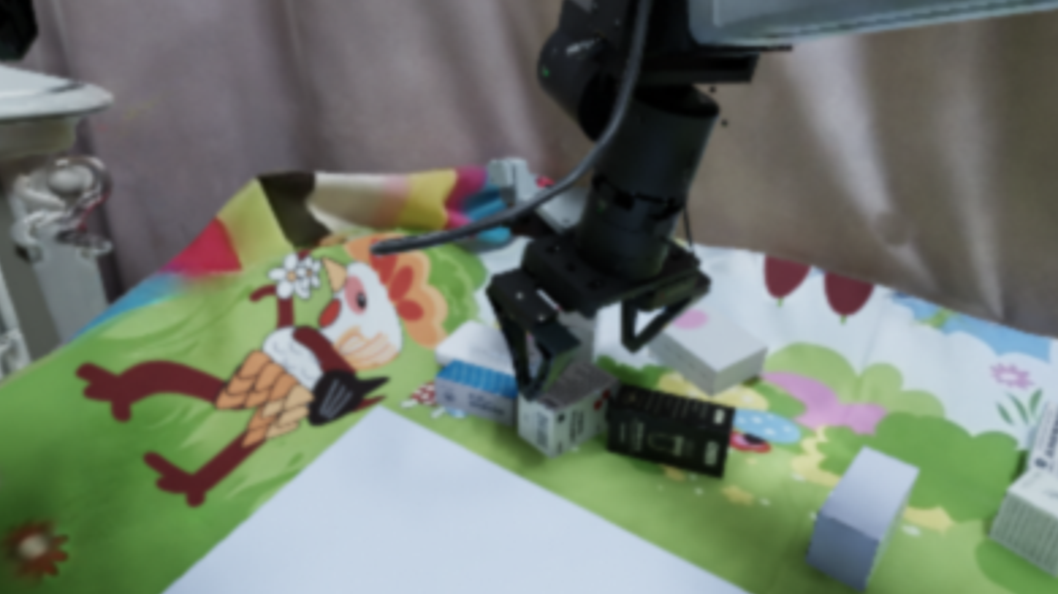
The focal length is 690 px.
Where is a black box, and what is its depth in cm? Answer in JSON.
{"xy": [644, 438], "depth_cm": 47.8}
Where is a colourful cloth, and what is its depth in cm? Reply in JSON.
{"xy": [370, 207], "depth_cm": 62.0}
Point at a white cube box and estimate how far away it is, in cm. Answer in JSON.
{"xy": [1043, 508], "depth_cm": 40.6}
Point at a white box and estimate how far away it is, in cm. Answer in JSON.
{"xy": [872, 511], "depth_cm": 39.5}
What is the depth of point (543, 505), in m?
0.42
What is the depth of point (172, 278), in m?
0.51
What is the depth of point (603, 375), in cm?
50.9
